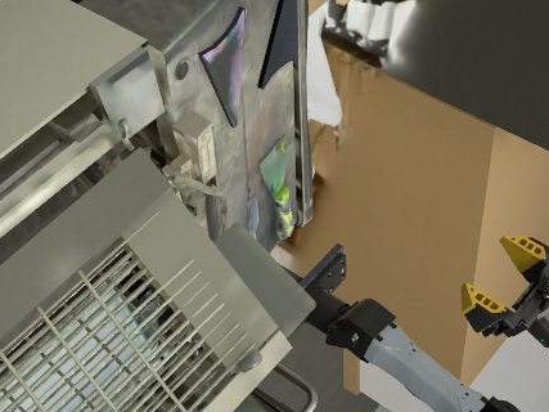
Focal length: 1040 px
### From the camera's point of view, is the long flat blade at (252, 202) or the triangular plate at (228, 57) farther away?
Comparing the triangular plate at (228, 57) with the long flat blade at (252, 202), the object at greater depth is the long flat blade.

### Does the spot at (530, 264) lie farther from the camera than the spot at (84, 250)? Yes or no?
yes

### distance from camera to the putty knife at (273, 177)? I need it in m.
The image puts the putty knife at (273, 177) at a depth of 1.46 m.

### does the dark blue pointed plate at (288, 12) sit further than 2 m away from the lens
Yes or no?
no

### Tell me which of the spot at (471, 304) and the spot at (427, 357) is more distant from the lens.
Depth comparison of the spot at (471, 304) and the spot at (427, 357): the farther is the spot at (427, 357).

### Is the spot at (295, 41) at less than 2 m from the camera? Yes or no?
yes

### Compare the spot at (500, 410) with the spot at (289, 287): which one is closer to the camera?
The nearer to the camera, of the spot at (500, 410) and the spot at (289, 287), is the spot at (289, 287).

